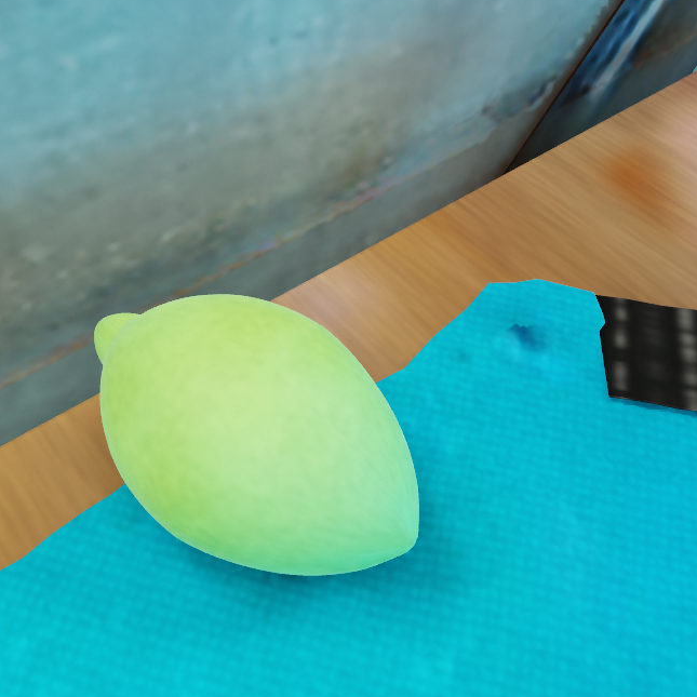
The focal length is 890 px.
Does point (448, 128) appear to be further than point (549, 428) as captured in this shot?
Yes

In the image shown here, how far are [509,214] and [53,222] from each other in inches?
4.88

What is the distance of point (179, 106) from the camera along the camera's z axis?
20.6 cm

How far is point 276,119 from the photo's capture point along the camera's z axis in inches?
9.06

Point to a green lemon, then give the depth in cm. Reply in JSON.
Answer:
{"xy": [273, 429], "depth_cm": 14.3}

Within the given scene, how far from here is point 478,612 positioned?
17.4 centimetres

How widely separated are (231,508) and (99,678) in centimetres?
4.6

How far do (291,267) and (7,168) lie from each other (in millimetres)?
109

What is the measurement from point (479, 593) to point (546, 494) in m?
0.028

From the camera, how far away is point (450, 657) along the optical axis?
16.8 centimetres

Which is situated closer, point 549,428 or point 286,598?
point 286,598

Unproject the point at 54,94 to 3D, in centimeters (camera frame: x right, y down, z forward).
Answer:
(-6.2, -5.4, 18.1)

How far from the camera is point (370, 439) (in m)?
0.149

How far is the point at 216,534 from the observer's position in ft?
0.486

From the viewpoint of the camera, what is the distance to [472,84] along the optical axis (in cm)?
27.9

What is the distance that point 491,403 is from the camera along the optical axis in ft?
0.671

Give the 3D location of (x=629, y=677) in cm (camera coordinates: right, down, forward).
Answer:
(5.1, 6.0, 16.8)

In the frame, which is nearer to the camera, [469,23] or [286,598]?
[286,598]
